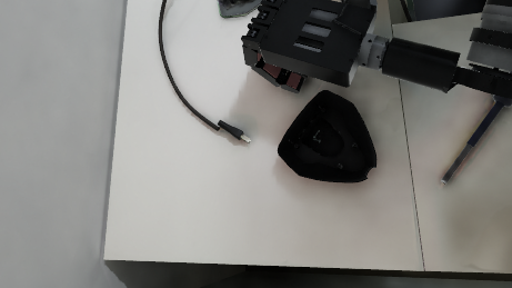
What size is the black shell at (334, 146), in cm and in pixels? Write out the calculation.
True span ≈ 13.3 cm
Edges: (297, 116), (367, 173)
Span in the image = sqrt((367 - 297)^2 + (173 - 116)^2) = 90 px
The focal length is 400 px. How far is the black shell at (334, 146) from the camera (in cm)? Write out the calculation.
Distance from the camera = focal length * true span / span in the image = 400 * 13.3 / 90 = 59.1 cm
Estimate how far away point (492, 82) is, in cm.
45.0
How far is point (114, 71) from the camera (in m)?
0.789
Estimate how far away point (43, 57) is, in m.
0.623
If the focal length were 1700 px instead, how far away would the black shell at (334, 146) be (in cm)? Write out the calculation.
Distance from the camera = focal length * true span / span in the image = 1700 * 13.3 / 90 = 251.2 cm
